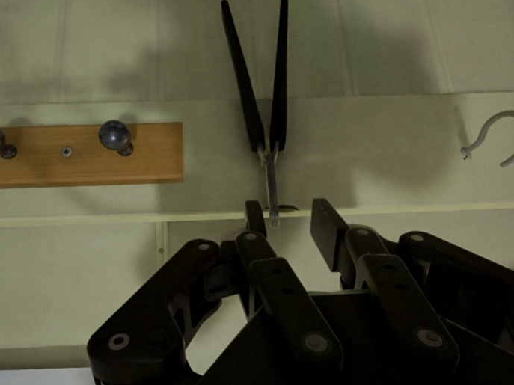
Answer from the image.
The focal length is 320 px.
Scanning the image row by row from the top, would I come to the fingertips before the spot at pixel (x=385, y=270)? Yes.
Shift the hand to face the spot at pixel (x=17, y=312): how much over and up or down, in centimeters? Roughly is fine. Shift it 18 centimeters left and 9 centimeters down.
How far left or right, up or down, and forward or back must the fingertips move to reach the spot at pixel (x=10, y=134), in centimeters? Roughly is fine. I'd say 18 centimeters left, 3 centimeters up and 7 centimeters forward.
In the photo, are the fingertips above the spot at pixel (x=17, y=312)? Yes.
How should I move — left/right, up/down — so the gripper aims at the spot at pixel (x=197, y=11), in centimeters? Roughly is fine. The offset is 5 centimeters left and 12 centimeters up.
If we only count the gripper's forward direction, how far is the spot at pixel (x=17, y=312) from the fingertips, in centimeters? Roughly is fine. About 3 centimeters along the axis.
